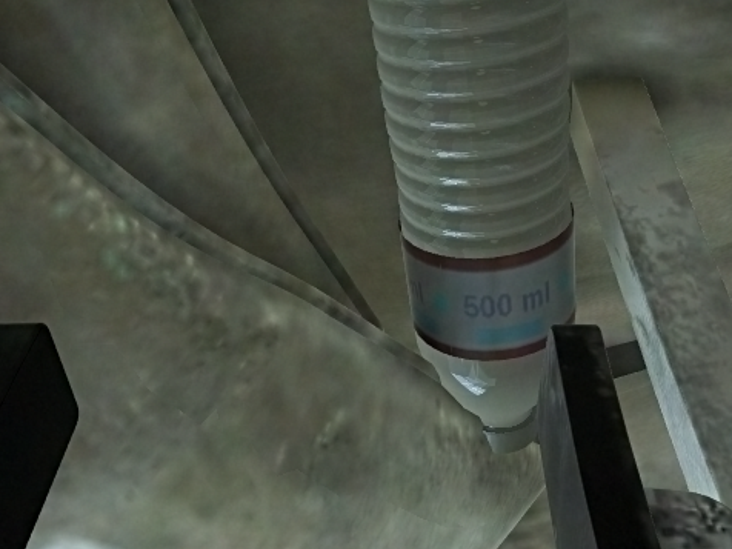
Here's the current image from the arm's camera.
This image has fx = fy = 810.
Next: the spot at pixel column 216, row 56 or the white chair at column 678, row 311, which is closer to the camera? The spot at pixel column 216, row 56
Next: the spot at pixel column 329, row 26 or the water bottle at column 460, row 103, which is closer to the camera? The water bottle at column 460, row 103
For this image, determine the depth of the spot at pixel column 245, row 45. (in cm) 28.8 centimeters
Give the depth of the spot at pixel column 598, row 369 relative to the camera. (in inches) 4.2 inches
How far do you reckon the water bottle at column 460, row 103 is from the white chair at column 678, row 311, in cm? 10.0 centimeters
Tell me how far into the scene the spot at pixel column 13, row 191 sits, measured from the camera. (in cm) 15.4 centimeters
